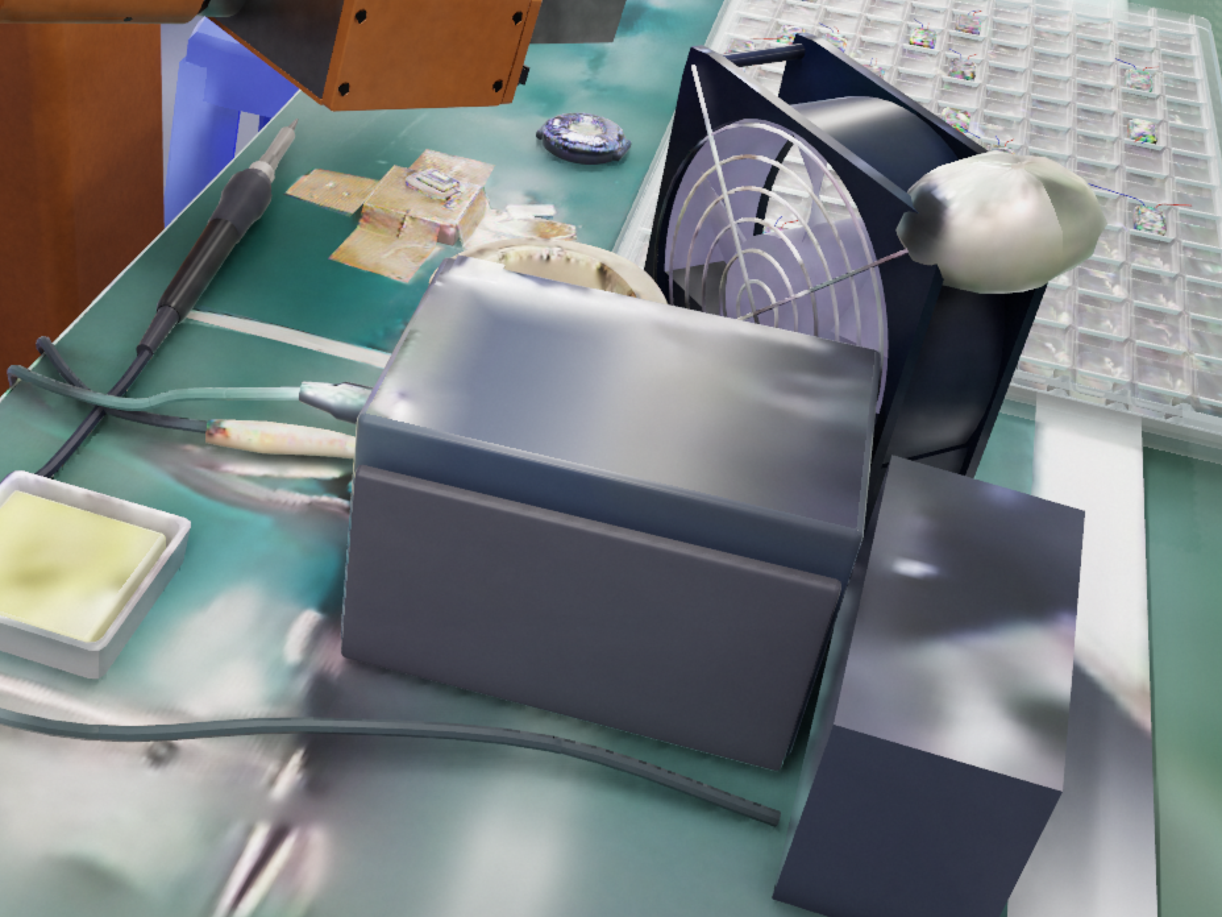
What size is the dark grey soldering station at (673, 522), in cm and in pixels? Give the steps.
Actual span ≈ 15.4 cm
Edges: (355, 443), (853, 567)
Apparent span = √((853 − 355)² + (567 − 443)²) = 513 px
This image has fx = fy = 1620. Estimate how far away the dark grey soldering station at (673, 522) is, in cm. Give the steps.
Distance = focal length × actual span ÷ apparent span = 1620 × 15.4 ÷ 513 = 48.6 cm
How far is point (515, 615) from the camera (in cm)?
52.2
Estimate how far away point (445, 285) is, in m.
0.56
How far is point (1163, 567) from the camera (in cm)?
66.3
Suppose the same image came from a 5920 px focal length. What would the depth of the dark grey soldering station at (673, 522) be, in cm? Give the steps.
Distance = focal length × actual span ÷ apparent span = 5920 × 15.4 ÷ 513 = 177.7 cm
